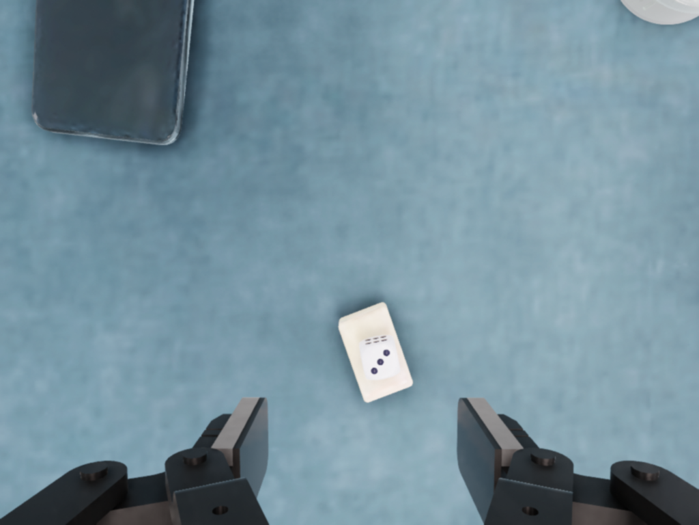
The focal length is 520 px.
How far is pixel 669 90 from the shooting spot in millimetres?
258

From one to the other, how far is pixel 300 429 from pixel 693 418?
20.6 centimetres

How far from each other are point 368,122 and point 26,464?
256mm

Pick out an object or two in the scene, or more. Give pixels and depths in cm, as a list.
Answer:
- white die (384, 355): 24.0 cm

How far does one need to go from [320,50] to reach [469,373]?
0.181 meters

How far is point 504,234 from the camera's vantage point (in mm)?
266

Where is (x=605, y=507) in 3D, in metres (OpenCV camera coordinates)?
(0.049, 0.047, 0.101)

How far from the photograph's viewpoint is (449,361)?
27.2cm

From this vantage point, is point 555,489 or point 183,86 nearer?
point 555,489

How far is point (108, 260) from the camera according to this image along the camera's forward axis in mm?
270

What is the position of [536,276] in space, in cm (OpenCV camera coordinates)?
(9.6, 0.7, 26.7)

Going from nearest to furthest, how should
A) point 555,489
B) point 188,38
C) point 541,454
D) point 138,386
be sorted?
point 555,489, point 541,454, point 188,38, point 138,386

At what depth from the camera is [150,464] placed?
0.917 feet

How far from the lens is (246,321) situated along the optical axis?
27.2 centimetres

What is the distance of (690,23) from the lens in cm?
25.5

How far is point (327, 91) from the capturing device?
0.854ft

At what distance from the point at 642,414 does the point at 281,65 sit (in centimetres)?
25.8

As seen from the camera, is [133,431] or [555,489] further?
[133,431]
